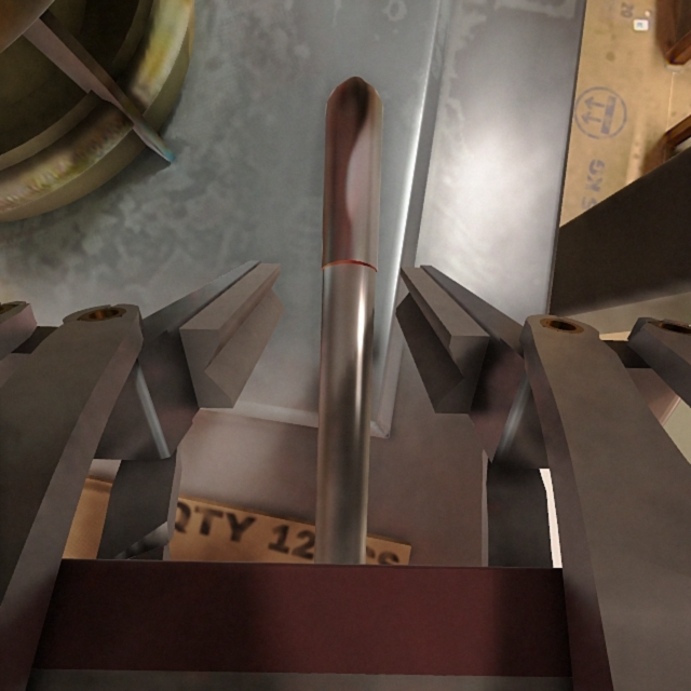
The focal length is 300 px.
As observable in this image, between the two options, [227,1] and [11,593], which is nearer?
[11,593]

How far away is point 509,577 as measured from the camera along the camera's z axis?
2.0 cm

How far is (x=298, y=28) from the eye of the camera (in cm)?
15.4

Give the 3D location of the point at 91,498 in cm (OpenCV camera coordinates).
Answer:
(-12.5, 7.5, 14.5)

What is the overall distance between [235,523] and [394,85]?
23.6cm

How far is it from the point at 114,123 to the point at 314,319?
0.115 m

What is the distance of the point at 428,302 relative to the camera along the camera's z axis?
7.4 centimetres

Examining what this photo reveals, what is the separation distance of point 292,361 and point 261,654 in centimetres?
13.1

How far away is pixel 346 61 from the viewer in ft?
0.504

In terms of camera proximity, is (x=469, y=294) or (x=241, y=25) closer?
(x=469, y=294)

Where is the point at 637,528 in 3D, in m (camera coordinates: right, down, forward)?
(0.018, 0.011, 0.018)

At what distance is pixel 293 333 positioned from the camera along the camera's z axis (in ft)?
0.479

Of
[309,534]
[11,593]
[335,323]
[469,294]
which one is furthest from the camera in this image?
[309,534]

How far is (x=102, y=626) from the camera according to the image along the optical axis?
1.7 cm

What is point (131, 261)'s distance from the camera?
0.482 feet

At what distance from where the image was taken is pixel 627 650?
13 mm

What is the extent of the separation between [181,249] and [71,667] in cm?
16.2
